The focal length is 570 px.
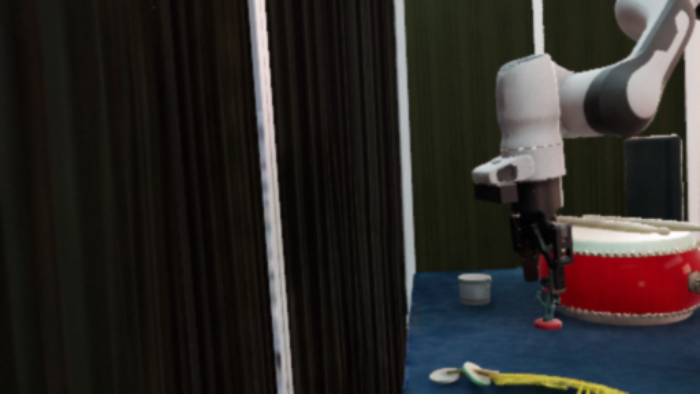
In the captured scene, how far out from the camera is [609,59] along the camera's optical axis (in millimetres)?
2454

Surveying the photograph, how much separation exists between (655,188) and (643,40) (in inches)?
52.46

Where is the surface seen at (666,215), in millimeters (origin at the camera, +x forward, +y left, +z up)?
(1884, -1046, -61)

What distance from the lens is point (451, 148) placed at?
2549mm

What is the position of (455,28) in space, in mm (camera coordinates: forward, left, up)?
(2513, -467, 744)

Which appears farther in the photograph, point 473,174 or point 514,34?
point 514,34

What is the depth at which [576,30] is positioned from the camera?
246.0cm

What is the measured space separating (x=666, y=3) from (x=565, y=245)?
0.386 metres

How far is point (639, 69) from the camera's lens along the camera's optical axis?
0.764 meters

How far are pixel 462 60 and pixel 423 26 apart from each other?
23.2 cm

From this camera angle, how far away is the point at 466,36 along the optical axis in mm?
2514

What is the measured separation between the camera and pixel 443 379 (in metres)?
0.667

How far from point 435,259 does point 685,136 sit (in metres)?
1.187

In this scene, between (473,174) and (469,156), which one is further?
(469,156)

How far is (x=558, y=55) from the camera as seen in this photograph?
2471mm

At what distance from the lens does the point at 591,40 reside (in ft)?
8.044

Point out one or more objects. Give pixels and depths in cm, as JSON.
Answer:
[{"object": "white lidded jar", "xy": [475, 296], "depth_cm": 100.4}, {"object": "wooden drumstick", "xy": [580, 220], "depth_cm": 99.6}, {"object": "office chair", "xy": [650, 158], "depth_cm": 199.0}]
